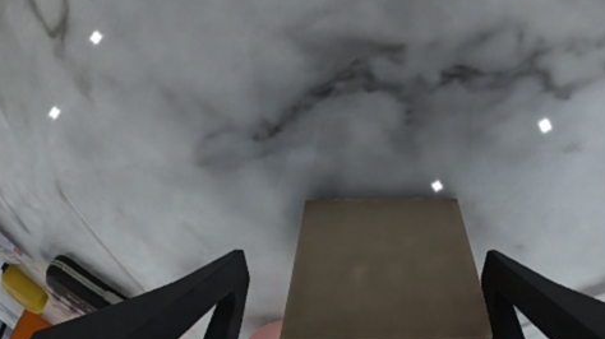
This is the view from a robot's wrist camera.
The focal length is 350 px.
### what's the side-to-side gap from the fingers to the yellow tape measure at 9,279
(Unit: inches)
11.6 in to the left.

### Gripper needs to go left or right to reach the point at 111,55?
Left.

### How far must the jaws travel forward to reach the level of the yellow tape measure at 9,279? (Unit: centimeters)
Around 2.8 cm.

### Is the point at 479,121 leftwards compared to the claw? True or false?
False.

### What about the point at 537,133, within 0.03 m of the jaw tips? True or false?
False.

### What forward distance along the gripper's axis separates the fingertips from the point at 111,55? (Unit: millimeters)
Around 8 mm.

